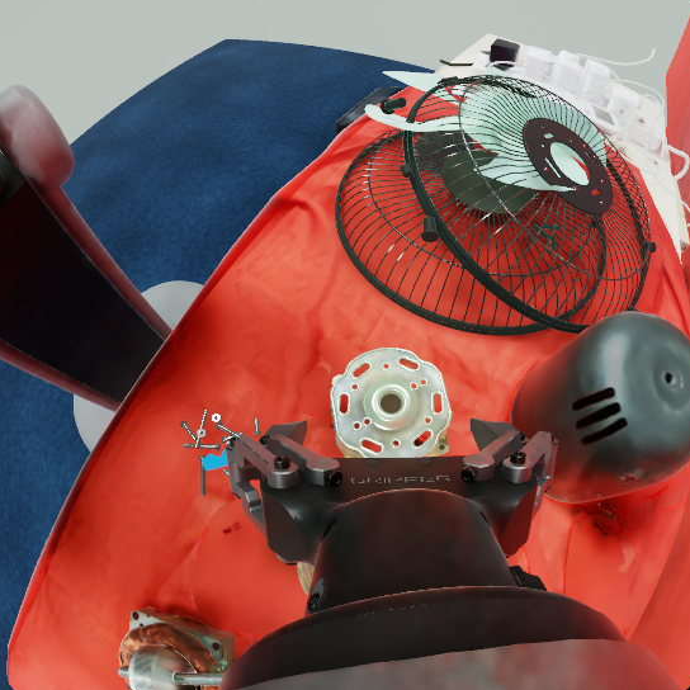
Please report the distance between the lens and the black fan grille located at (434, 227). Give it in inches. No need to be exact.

9 in

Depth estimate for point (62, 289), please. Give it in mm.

385 mm

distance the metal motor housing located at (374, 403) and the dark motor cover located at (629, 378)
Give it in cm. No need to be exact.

14 cm

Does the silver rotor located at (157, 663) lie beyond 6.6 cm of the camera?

Yes

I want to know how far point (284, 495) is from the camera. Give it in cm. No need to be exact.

11 cm

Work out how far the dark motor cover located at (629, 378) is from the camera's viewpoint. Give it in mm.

140 mm

